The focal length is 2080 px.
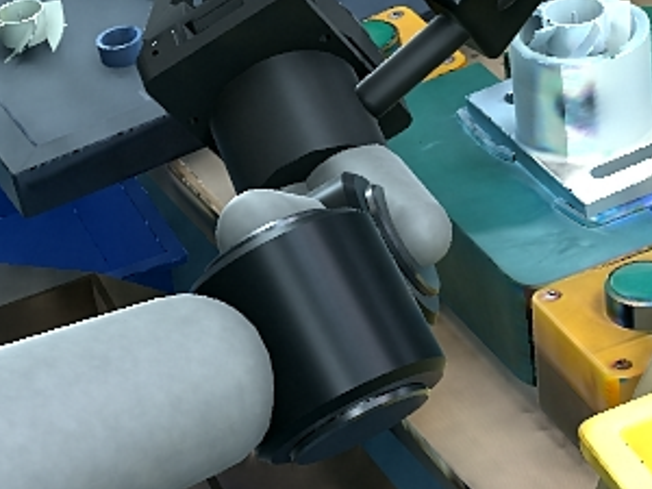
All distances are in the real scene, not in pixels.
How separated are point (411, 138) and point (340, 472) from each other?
63.4 cm

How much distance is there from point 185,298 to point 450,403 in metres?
0.238

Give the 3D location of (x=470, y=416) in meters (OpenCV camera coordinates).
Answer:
(0.056, 0.067, 0.807)

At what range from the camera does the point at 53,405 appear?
55.9cm

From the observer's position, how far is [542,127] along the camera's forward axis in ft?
2.727

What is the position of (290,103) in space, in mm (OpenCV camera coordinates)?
(-12, -49, 729)

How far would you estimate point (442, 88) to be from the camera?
915 mm

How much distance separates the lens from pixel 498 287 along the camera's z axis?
0.806 meters

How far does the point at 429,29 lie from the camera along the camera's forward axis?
2.427 feet

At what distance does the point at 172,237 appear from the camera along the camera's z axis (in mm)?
2006

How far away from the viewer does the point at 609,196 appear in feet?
2.664

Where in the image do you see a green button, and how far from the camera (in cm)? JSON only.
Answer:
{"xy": [637, 283], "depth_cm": 75.7}

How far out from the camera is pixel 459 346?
2.774ft
